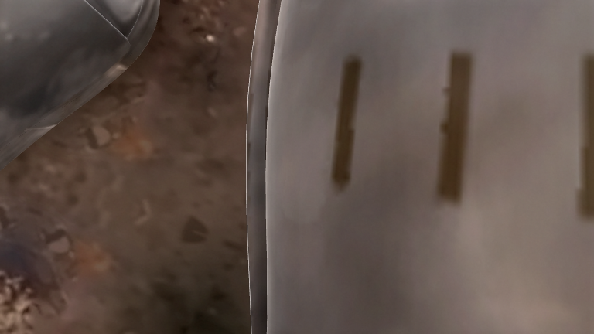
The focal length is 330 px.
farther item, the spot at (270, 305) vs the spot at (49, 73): the spot at (49, 73)
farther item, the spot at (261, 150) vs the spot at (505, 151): the spot at (261, 150)
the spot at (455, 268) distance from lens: 43 millimetres
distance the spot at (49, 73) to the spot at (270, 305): 174 millimetres
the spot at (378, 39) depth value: 53 millimetres
